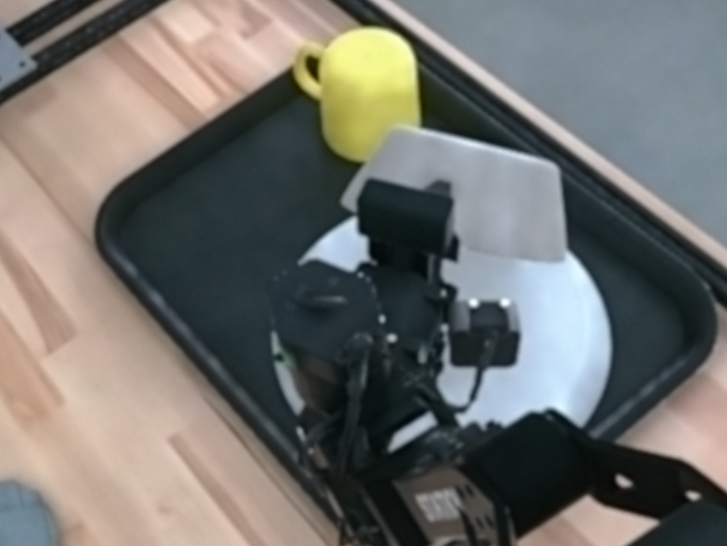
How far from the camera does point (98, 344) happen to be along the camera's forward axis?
950 mm

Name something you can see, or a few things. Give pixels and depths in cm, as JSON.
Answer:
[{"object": "yellow mug", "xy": [349, 81], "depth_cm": 97.0}]

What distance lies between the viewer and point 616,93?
2.168 m

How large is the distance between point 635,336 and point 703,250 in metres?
0.089

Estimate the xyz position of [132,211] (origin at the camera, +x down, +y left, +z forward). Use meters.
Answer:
(-0.056, 0.208, 1.020)

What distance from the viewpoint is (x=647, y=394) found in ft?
2.896

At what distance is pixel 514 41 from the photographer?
2.253 meters

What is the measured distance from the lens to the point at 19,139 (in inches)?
42.52

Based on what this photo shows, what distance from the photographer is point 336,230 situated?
966mm

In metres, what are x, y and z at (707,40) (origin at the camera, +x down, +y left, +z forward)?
(-0.434, -0.626, 2.226)

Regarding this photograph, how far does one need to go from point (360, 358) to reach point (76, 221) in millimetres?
504

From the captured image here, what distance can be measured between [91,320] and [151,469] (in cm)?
15.1

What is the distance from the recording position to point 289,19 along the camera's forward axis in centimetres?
114.7

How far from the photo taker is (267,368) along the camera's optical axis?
927mm
